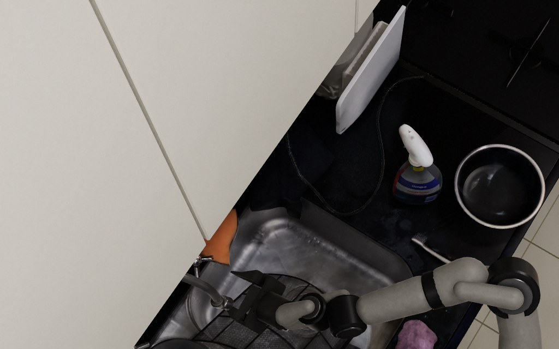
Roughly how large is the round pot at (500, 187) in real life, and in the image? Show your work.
True span ≈ 17.8 cm
Opposite edges: (454, 186), (545, 186)
Apparent span = 545 - 454 = 91 px
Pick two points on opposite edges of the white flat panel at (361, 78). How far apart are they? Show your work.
True span ≈ 25.5 cm
Opposite edges: (336, 117), (404, 14)
Apparent span = √((404 - 336)² + (117 - 14)²) = 123 px
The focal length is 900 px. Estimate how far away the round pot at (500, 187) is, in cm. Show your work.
Depth = focal length × true span / apparent span = 900 × 17.8 / 91 = 176.0 cm
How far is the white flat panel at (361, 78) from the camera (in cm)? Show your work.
Depth = focal length × true span / apparent span = 900 × 25.5 / 123 = 186.6 cm
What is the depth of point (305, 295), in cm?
158.1
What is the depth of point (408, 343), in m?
1.723
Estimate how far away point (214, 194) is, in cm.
103.1
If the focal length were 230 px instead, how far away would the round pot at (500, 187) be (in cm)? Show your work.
Depth = focal length × true span / apparent span = 230 × 17.8 / 91 = 45.0 cm
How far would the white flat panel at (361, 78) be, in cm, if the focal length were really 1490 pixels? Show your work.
Depth = focal length × true span / apparent span = 1490 × 25.5 / 123 = 308.9 cm
